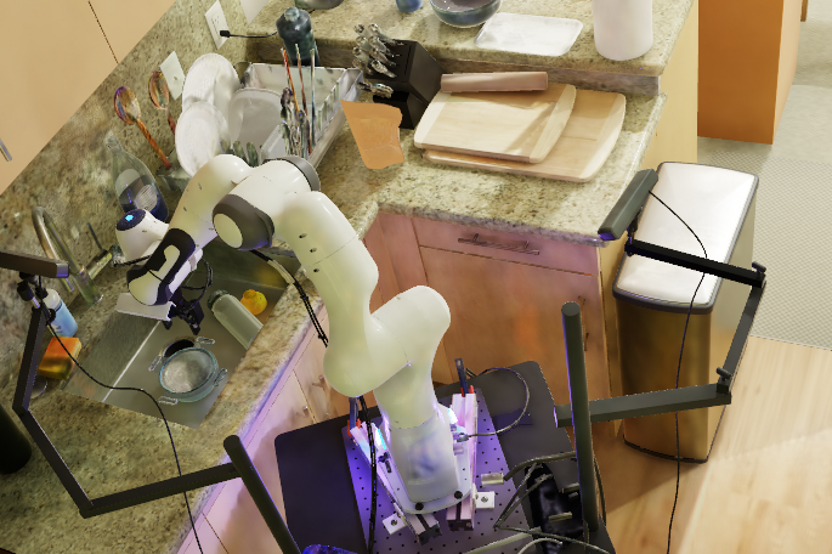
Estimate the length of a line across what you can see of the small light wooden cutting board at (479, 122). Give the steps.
True span ~ 37.0 cm
Opposite edges: (419, 122), (566, 122)
Span in pixels = 566 - 419 = 147 px
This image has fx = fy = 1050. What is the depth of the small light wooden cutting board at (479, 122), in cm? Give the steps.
Depth = focal length * true span / span in pixels = 1050 * 37.0 / 147 = 264.3 cm
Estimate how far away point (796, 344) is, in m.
3.04
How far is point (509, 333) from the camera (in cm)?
277.0
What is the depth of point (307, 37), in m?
2.83
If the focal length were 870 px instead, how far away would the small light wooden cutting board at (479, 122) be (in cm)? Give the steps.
Depth = focal length * true span / span in pixels = 870 * 37.0 / 147 = 219.0 cm
